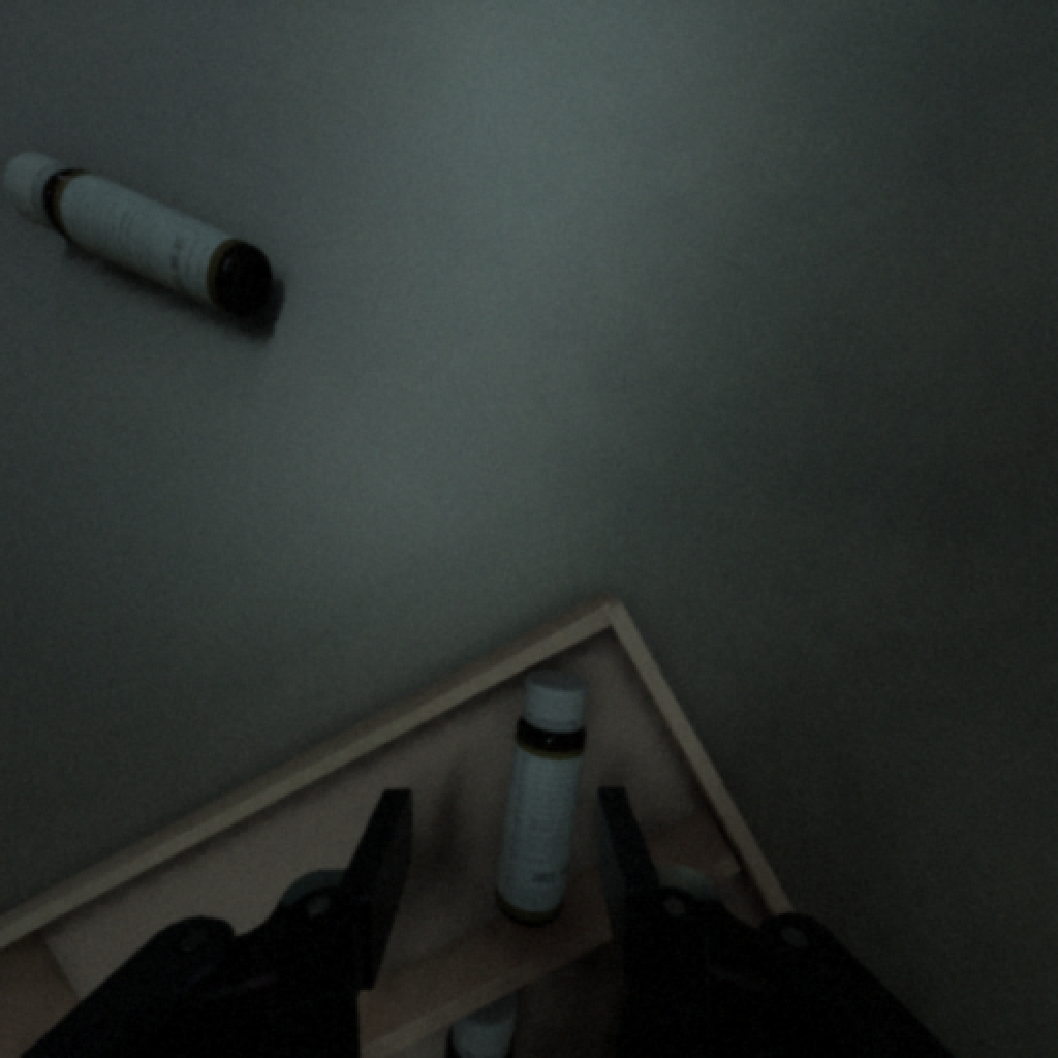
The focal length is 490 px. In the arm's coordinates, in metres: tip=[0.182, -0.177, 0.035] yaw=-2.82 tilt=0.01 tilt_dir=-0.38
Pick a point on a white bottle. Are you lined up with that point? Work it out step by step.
White bottle: pixel (104, 224)
Spot straight below the gripper: (511, 766)
Gap right in the picture: about -0.128 m
Gap up in the picture: about 0.175 m
Picture right, in the arm's axes = (cos(yaw), sin(yaw)) = (cos(-2.82), sin(-2.82)) = (-0.949, -0.316)
Picture up, in the arm's axes = (-sin(yaw), cos(yaw)) = (0.316, -0.949)
Move = gap right * picture right + gap up * picture up = -0.128 * (-0.949, -0.316) + 0.175 * (0.316, -0.949) = (0.177, -0.126) m
Goal = tip + move = (0.182, -0.177) + (0.177, -0.126) = (0.359, -0.303) m
Distance to move = sqrt(0.177^2 + (-0.126)^2) = 0.217 m
Lined up (within 0.02 m)? 0.217 >= 0.02, so no
